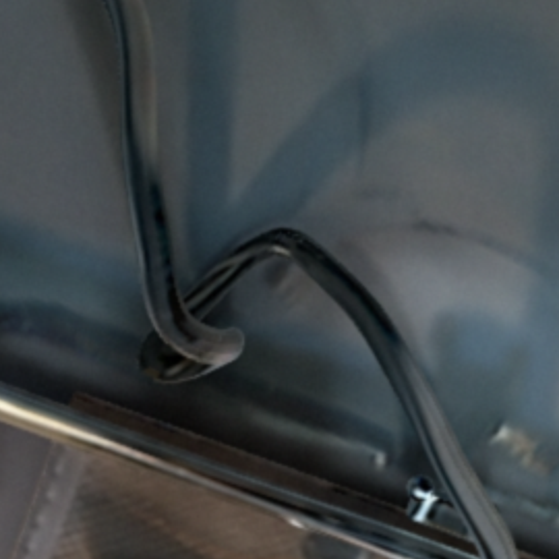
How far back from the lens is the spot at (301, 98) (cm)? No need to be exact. 20
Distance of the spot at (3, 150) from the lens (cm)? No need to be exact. 21
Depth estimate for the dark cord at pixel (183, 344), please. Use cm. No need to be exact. 18
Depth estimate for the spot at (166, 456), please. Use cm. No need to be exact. 21
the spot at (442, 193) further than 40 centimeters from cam no
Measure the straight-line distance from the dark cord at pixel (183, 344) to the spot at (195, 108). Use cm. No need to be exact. 4
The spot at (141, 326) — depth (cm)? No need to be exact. 21
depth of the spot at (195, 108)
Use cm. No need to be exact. 20
